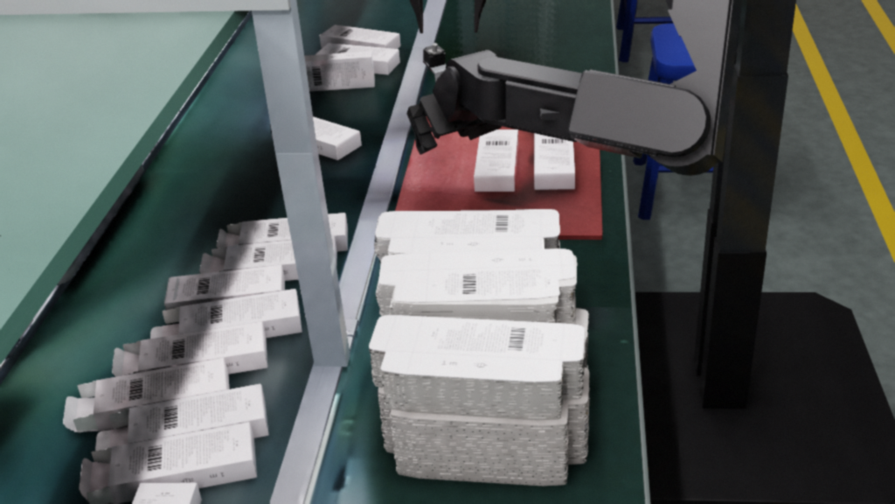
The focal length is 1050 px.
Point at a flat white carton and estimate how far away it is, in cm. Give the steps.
Position in the image: (530, 357)
Edges: (369, 344), (582, 354)
Apparent span = √((582 − 369)² + (354 − 344)²) = 213 px
Real span ≈ 22.6 cm
Depth = focal length × real span ÷ apparent span = 1050 × 22.6 ÷ 213 = 111.4 cm
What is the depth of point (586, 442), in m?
1.139
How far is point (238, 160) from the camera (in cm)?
179.9
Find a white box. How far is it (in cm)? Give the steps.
Position in the image: (117, 463)
Edges: (79, 481), (255, 449)
Apparent span = √((255 − 79)² + (481 − 449)²) = 179 px
Real span ≈ 19.4 cm
Depth = focal length × real span ÷ apparent span = 1050 × 19.4 ÷ 179 = 113.8 cm
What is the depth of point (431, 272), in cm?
122.2
